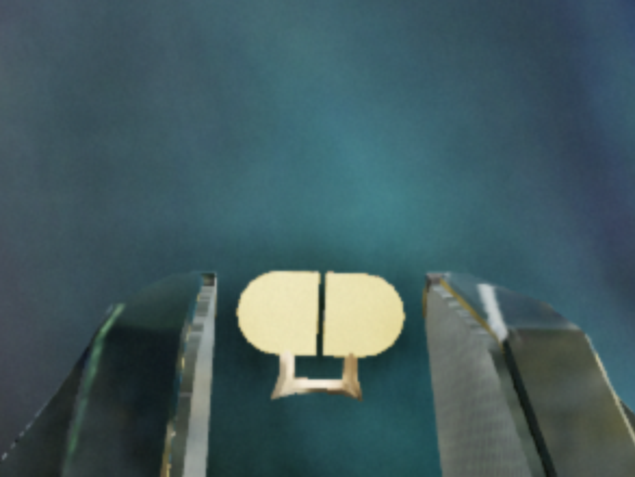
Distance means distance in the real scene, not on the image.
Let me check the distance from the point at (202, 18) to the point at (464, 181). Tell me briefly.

0.039 m or so.

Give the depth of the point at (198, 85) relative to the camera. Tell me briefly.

Roughly 0.118 m.

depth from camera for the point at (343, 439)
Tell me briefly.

Approximately 0.123 m.

